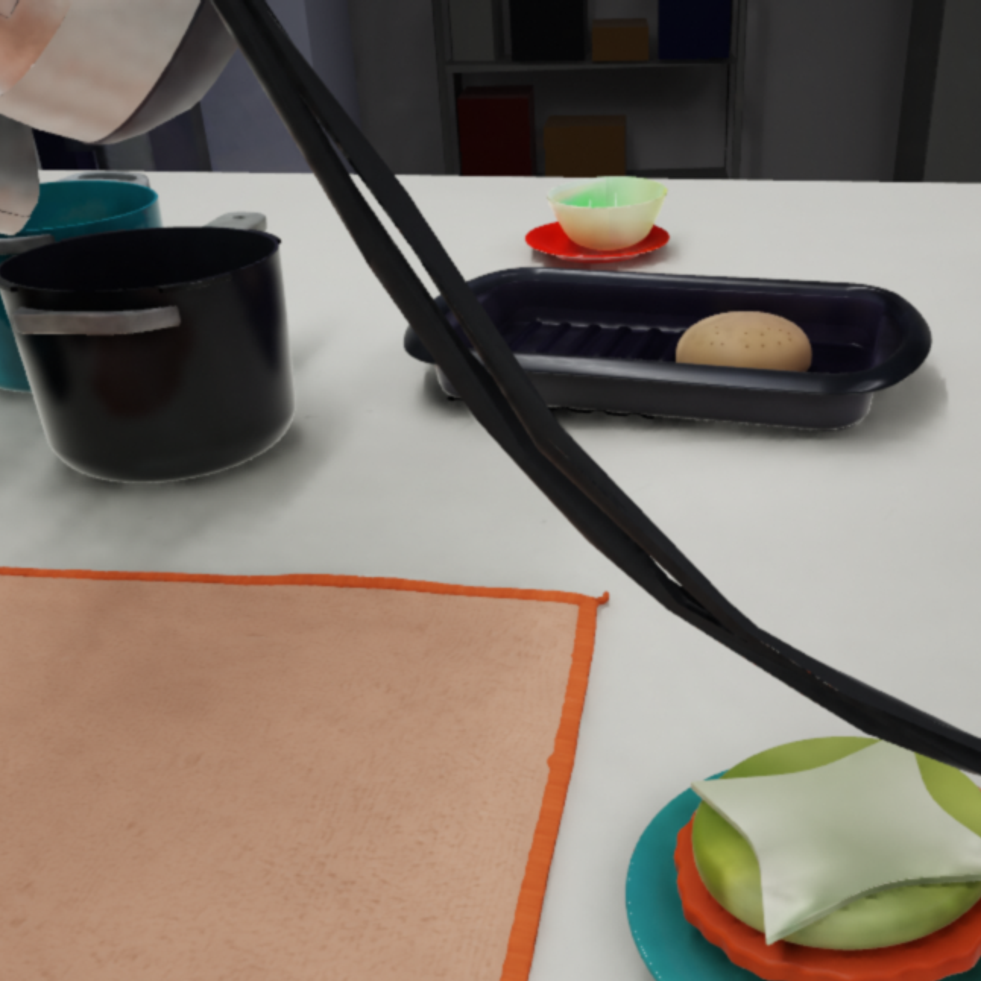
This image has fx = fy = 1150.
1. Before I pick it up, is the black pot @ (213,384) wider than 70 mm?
Yep
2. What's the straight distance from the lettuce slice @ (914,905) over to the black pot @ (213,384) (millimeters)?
356 mm
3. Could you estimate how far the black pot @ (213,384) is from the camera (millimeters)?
470 mm
